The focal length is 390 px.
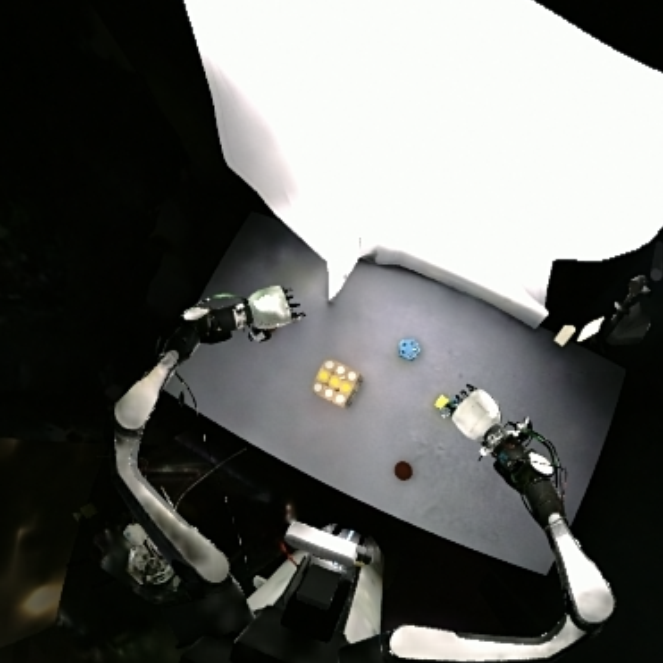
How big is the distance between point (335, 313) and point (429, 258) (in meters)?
0.288

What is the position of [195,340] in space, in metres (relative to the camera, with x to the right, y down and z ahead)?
(-0.279, 0.016, 0.763)

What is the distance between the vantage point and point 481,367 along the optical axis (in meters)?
0.916

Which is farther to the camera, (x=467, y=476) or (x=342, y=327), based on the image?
(x=342, y=327)

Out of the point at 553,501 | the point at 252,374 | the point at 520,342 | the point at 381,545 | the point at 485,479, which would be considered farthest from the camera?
the point at 381,545

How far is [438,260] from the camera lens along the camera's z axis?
2.855 feet

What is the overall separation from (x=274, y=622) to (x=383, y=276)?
84.4 cm

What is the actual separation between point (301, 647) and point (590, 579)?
0.428 m

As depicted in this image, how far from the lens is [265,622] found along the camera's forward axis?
476 mm

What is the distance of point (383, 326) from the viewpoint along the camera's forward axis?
0.988 metres

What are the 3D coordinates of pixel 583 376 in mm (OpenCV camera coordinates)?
(657, 112, 858)

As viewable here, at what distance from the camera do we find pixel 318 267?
1064 millimetres

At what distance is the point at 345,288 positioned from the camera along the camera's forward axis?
103.3 cm

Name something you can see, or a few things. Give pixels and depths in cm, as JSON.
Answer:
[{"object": "white curtain", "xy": [494, 281], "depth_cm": 81.6}, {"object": "puzzle cube", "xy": [345, 383], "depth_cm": 87.6}]

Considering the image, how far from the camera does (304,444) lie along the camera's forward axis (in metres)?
0.943

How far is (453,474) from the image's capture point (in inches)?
33.82

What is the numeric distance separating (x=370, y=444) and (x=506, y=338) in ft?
1.441

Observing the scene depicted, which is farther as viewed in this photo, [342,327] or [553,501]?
[342,327]
